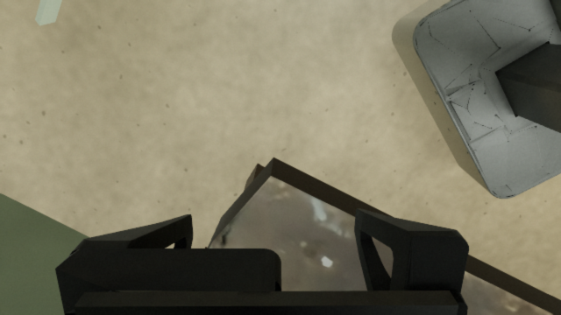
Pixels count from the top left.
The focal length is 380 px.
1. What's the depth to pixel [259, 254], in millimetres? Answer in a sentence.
The distance between the lens and pixel [259, 254] is 123 millimetres.
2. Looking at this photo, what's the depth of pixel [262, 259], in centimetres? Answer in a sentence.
Pixel [262, 259] sits 12.0 centimetres from the camera.
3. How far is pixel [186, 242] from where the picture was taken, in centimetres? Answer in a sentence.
Pixel [186, 242] has a depth from the camera of 19.4 centimetres.
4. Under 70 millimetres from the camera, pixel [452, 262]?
no
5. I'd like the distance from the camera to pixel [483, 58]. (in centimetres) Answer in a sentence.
Relative to the camera, pixel [483, 58] sits at a depth of 82.9 centimetres.
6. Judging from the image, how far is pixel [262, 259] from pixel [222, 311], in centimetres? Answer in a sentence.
As the crow flies, pixel [262, 259] to pixel [222, 311] is 2.3 centimetres.
